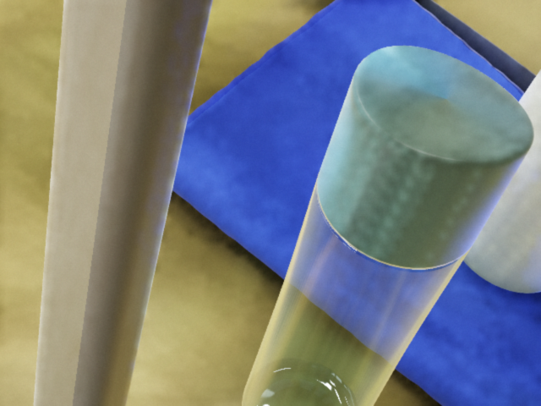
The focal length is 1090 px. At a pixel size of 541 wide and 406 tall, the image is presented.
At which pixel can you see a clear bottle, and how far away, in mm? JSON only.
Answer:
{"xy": [330, 342], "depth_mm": 264}

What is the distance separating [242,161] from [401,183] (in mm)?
143

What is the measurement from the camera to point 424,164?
0.690 ft

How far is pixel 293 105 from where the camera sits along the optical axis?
1.228 feet

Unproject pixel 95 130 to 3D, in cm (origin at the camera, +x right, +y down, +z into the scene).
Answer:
(-2.3, -1.0, 14.5)

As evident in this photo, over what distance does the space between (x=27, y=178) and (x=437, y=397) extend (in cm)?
15.2

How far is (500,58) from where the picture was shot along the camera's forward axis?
0.423 m

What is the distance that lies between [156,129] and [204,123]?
0.219 meters

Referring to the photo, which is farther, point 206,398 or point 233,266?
point 233,266

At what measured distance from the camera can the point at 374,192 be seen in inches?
8.73

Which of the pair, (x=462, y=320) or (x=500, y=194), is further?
(x=462, y=320)

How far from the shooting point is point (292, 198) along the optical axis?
0.349m

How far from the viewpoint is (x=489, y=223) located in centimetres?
34.6

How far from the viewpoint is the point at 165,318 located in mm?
339

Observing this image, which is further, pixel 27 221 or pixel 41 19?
pixel 41 19

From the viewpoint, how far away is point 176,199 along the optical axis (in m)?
0.370

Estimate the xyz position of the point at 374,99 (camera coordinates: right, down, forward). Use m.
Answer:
(0.021, -0.021, 0.218)
